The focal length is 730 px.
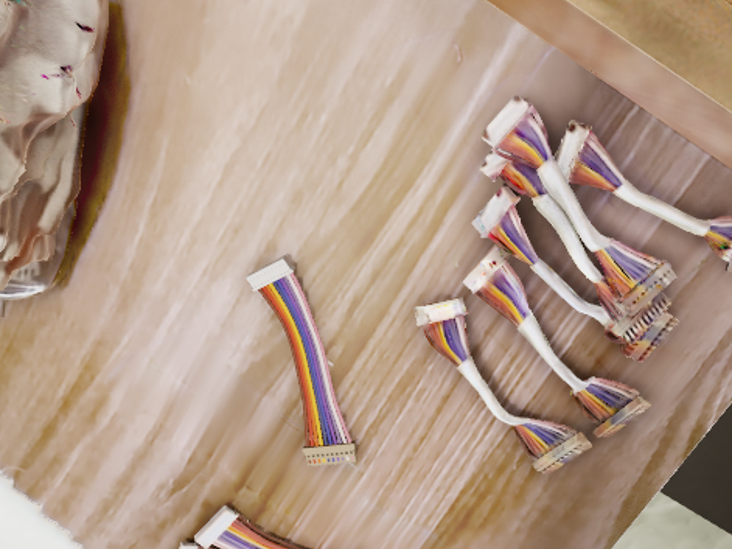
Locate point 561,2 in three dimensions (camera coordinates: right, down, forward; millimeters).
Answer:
(42, -58, 158)

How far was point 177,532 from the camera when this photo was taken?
399 mm

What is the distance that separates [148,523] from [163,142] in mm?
203

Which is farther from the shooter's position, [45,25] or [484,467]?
[484,467]

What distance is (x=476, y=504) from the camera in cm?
36.6

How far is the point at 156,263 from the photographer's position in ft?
1.176

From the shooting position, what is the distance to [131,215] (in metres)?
0.354

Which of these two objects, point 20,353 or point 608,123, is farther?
point 20,353

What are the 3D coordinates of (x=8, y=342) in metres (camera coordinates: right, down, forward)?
(-0.177, 0.035, 0.383)

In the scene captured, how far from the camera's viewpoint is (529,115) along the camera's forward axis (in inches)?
12.02

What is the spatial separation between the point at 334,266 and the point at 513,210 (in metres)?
0.087

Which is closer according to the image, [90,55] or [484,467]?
[90,55]

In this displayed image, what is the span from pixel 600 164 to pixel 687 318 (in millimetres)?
84

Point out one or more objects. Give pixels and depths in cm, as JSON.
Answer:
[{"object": "multicolored wire connector", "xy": [230, 529], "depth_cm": 38.6}]

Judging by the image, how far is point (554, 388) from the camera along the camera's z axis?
0.343 meters

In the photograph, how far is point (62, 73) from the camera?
0.295 meters

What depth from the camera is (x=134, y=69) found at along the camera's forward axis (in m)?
0.336
